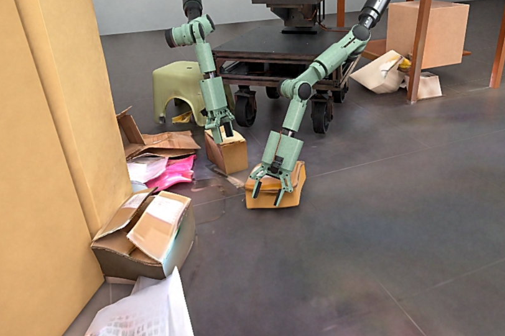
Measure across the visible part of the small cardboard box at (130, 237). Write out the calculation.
Real size: about 26.1 cm
Opposite edges: (92, 243), (195, 227)
Size in the image = sqrt((195 - 92)^2 + (243 - 227)^2) = 104 px
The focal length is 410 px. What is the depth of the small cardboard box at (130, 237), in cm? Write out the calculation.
Depth = focal length * real size / size in the image = 410 * 26.1 / 104 = 102.9 cm
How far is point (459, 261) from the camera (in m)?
1.030
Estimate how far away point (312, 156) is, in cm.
157.1
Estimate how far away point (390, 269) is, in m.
1.011
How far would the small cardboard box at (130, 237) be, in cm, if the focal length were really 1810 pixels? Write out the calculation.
Depth = focal length * real size / size in the image = 1810 * 26.1 / 104 = 454.2 cm
